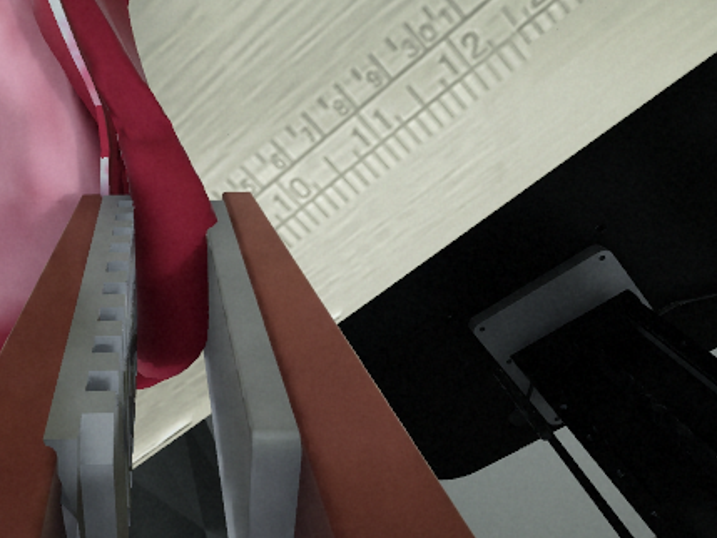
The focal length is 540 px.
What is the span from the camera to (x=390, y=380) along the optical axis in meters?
0.79

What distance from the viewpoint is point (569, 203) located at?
717mm

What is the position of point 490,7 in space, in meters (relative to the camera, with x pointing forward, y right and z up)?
(0.131, 0.027, 0.059)

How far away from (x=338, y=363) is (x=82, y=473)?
1.9cm

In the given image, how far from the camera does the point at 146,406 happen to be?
0.531 feet

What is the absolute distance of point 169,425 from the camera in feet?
0.55

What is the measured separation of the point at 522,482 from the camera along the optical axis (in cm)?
139.2

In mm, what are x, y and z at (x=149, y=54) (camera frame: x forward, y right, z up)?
(115, -48, 50)

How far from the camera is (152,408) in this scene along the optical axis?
6.41 inches

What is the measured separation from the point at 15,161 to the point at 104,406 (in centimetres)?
5.7

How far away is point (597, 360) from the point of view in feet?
2.31

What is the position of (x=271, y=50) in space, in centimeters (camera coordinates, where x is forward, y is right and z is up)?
(12.3, -2.0, 5.1)

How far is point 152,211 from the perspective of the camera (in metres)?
0.06

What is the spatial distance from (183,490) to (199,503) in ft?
0.14

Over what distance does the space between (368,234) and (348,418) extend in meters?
0.12

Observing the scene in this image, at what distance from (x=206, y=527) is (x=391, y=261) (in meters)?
0.93

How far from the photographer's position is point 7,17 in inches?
2.87
